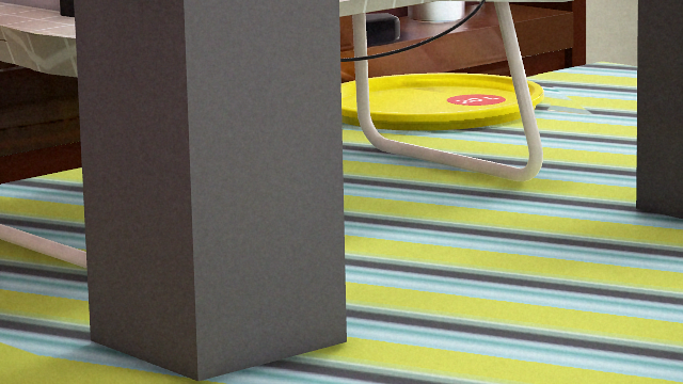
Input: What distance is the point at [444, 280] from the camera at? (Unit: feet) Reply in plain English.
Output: Roughly 6.2 feet.
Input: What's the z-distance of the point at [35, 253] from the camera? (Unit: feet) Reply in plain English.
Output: Close to 6.6 feet.
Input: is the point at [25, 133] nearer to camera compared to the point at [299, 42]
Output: no
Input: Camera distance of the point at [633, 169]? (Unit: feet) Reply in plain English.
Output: About 7.5 feet from the camera.
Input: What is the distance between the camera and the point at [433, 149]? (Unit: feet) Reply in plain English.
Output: Its depth is about 7.7 feet.
